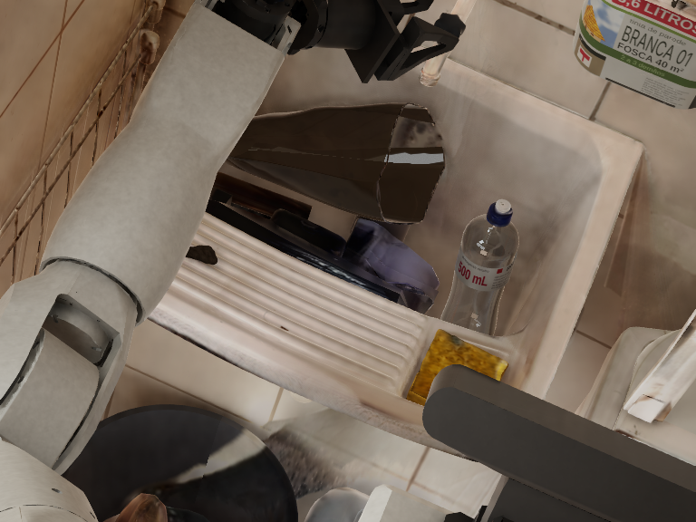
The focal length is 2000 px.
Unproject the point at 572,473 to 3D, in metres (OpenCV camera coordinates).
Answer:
(0.117, 0.111, 1.044)

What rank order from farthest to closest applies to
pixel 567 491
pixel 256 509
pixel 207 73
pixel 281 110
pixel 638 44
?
pixel 256 509 > pixel 281 110 > pixel 638 44 > pixel 207 73 > pixel 567 491

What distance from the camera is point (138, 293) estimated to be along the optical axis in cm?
158.7

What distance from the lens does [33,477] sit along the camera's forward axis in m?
1.332

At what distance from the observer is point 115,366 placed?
1.558 metres

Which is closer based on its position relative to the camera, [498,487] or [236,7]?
[498,487]

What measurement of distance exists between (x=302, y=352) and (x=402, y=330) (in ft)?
0.463

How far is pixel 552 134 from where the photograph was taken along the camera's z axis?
7.047 feet

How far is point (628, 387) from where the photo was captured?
2.067 m

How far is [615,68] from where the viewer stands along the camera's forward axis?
1845 millimetres

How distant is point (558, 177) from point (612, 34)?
39.0 cm

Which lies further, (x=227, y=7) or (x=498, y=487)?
(x=227, y=7)

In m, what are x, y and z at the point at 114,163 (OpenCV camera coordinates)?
(-0.190, -0.079, 1.625)

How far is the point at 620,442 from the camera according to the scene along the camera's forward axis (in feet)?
3.496

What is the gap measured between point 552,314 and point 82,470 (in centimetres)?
93.3

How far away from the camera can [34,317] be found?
1.537m

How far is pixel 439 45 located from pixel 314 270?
30.0cm
